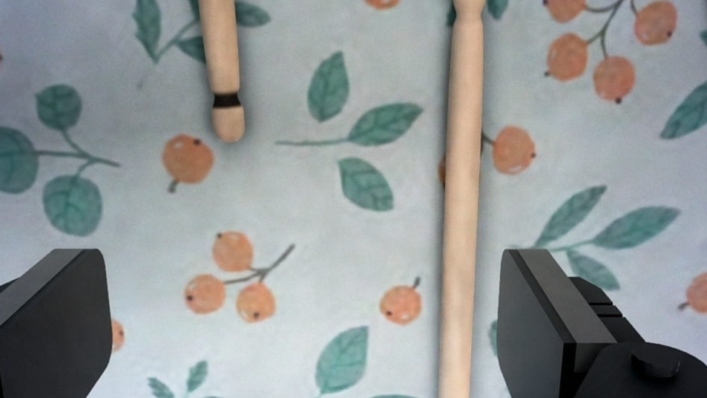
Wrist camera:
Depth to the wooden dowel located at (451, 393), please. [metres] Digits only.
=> 0.383
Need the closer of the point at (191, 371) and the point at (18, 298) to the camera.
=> point at (18, 298)
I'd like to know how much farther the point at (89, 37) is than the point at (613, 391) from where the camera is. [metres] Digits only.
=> 0.269
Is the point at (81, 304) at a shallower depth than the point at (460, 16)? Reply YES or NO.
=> YES.
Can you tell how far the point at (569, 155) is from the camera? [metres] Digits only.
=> 0.366
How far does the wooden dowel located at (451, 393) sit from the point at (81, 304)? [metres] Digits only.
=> 0.298
